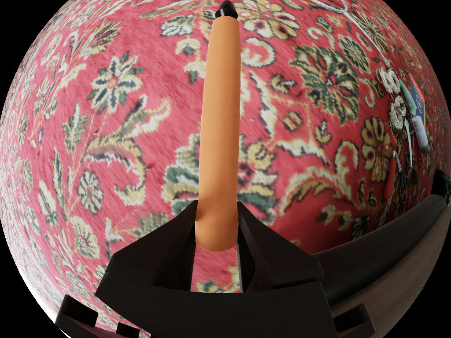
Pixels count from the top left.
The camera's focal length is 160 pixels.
Distance of the small scissors seen at (402, 178) from the lens? 18.8 centimeters
Robot self-check: advance 5 centimeters in gripper direction; still short of the white string coils seen at (395, 122)? Return a boolean. true
To center the gripper on the small scissors seen at (402, 178), go left or right? right
how do i move the hand so it points straight at the white string coils seen at (395, 122), left/right and up/down 35.2 centimeters right / 7.9 centimeters up
